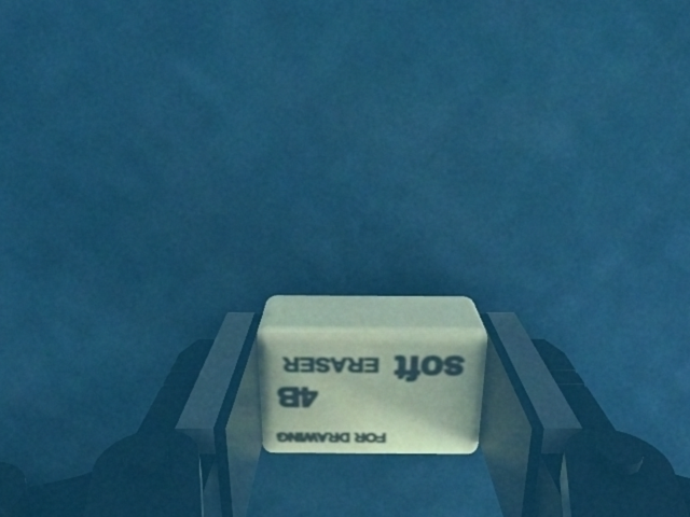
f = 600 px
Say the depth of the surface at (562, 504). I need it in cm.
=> 7.1 cm
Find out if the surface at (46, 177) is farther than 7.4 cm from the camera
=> yes
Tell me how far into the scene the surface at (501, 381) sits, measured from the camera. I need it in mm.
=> 94 mm
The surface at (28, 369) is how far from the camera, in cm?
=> 14.0 cm
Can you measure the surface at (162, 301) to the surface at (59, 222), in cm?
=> 2.7 cm
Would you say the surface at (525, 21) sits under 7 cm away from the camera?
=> no
